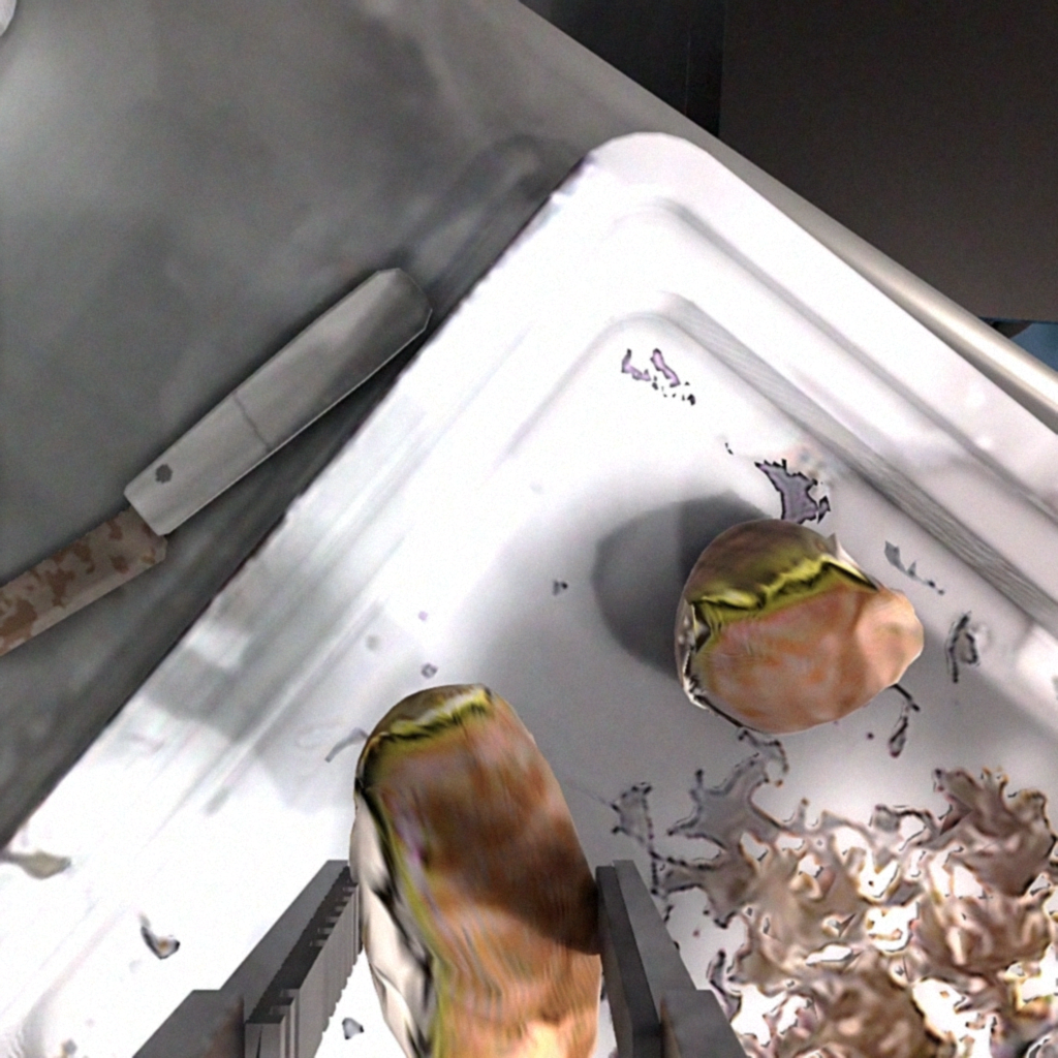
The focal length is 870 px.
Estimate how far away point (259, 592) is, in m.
0.195
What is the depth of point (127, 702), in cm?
19.5
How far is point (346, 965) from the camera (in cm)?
13.0
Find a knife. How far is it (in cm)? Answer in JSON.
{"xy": [74, 569], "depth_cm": 23.5}
